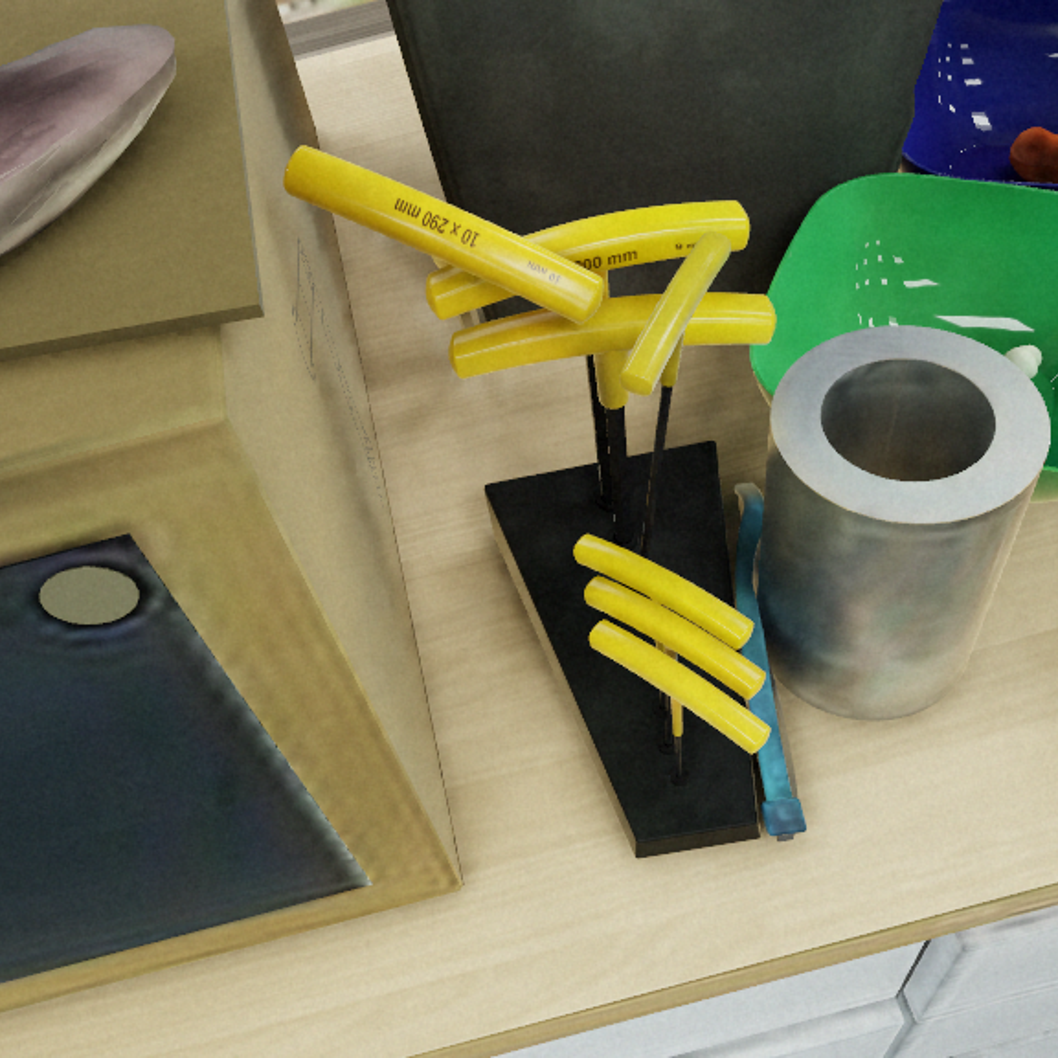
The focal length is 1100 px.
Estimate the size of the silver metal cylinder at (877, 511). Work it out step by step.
Physical size ≈ 17.9 cm
Opposite edges: (805, 701), (946, 331)
Size in pixels = √((946 − 805)² + (701 − 331)²) = 396 px
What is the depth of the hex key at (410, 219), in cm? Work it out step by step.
Physical size ≈ 12.9 cm
Opposite edges: (286, 165), (600, 304)
Size in pixels = √((600 − 286)² + (304 − 165)²) = 343 px
Distance = focal length × physical size / size in pixels = 1100 × 12.9 / 343 = 41.4 cm
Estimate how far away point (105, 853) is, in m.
0.392
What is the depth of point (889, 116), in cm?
59.4
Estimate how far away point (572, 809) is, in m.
0.512
